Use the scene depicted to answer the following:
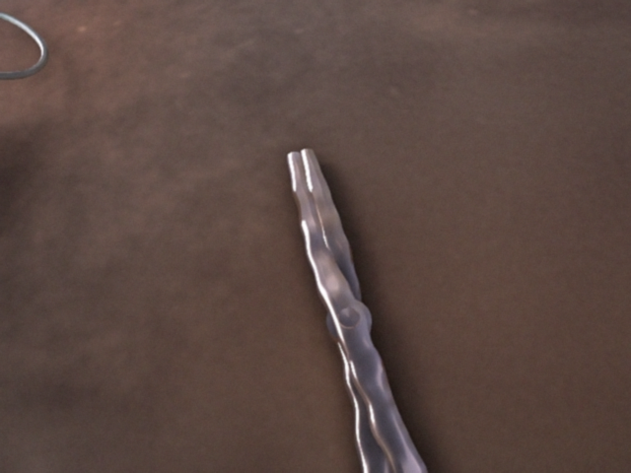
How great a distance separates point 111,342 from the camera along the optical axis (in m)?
0.19

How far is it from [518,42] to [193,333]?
0.784 ft

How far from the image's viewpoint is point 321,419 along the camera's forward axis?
172mm

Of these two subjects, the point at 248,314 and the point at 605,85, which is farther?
the point at 605,85

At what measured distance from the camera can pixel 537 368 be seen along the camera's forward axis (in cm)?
17.6

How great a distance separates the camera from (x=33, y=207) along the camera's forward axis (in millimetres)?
231

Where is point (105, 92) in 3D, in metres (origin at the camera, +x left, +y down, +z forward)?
(0.124, -0.086, 0.268)

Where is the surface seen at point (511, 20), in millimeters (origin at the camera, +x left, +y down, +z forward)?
(-118, -130, 272)

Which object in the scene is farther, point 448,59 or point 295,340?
point 448,59

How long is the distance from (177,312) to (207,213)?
5.1cm

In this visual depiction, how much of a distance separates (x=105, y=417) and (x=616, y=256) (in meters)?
0.22

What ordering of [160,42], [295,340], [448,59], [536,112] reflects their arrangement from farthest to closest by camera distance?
[160,42], [448,59], [536,112], [295,340]

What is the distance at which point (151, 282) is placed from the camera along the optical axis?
0.675 feet

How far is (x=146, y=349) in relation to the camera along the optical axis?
19.1 centimetres

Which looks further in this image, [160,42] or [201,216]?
[160,42]

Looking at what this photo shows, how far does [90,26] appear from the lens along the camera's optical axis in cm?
29.9

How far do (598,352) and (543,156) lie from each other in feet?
0.32

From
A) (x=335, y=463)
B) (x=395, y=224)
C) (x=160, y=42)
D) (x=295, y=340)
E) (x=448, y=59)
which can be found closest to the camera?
(x=335, y=463)

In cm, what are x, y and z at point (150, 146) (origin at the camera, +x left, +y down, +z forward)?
(9.0, -4.9, 24.5)

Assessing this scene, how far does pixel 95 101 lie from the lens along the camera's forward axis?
0.27m

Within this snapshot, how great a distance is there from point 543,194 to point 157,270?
184mm

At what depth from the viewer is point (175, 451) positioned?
0.560 feet

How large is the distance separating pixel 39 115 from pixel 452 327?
254 millimetres
